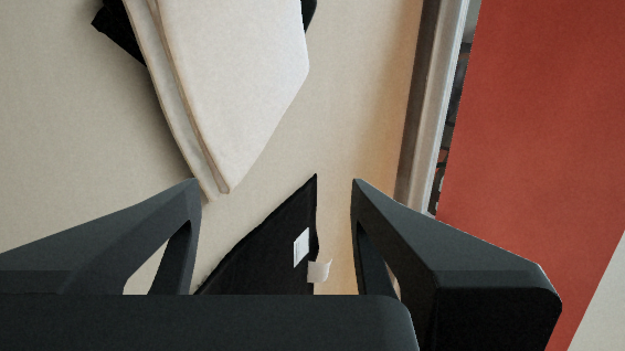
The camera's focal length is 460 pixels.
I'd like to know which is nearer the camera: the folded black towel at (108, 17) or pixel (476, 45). folded black towel at (108, 17)
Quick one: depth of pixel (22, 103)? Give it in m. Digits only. 0.19
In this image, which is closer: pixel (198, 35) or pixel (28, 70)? pixel (28, 70)
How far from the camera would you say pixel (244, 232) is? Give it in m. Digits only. 0.40
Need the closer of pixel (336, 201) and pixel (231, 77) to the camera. pixel (231, 77)
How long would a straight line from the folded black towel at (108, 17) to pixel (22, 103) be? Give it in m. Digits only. 0.06
